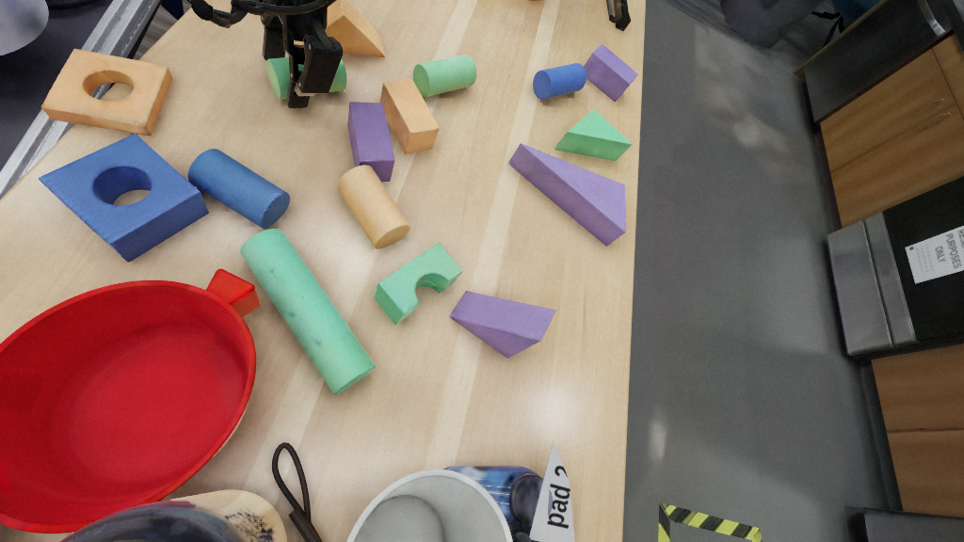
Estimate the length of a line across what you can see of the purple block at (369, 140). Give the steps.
Physical size ≈ 4.4 cm
Edge pixels: (351, 144), (390, 137)
Size in the image = √((390 − 351)² + (144 − 137)²) = 40 px
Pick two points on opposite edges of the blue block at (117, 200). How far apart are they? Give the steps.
Physical size ≈ 7.9 cm
Edge pixels: (92, 229), (159, 155)
Size in the image = √((159 − 92)² + (229 − 155)²) = 100 px
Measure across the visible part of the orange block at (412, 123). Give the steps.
Physical size ≈ 8.4 cm
Edge pixels: (390, 81), (426, 149)
Size in the image = √((426 − 390)² + (149 − 81)²) = 77 px
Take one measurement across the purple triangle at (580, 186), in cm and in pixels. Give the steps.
Physical size ≈ 14.5 cm
Edge pixels: (535, 148), (625, 224)
Size in the image = √((625 − 535)² + (224 − 148)²) = 118 px
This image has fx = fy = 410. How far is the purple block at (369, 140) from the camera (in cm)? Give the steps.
Distance = focal length × physical size / size in the image = 410 × 4.4 / 40 = 45.1 cm
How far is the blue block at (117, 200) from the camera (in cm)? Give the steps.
Distance = focal length × physical size / size in the image = 410 × 7.9 / 100 = 32.4 cm
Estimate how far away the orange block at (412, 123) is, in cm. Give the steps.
Distance = focal length × physical size / size in the image = 410 × 8.4 / 77 = 44.7 cm
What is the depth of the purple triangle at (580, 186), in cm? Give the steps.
Distance = focal length × physical size / size in the image = 410 × 14.5 / 118 = 50.4 cm
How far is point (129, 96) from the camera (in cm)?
38.4
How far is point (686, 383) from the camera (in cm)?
176.8
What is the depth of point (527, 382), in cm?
42.3
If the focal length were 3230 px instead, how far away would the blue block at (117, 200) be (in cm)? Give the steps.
Distance = focal length × physical size / size in the image = 3230 × 7.9 / 100 = 255.2 cm
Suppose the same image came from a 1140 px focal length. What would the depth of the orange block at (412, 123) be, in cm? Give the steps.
Distance = focal length × physical size / size in the image = 1140 × 8.4 / 77 = 124.4 cm
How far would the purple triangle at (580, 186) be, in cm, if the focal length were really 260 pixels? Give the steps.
Distance = focal length × physical size / size in the image = 260 × 14.5 / 118 = 31.9 cm
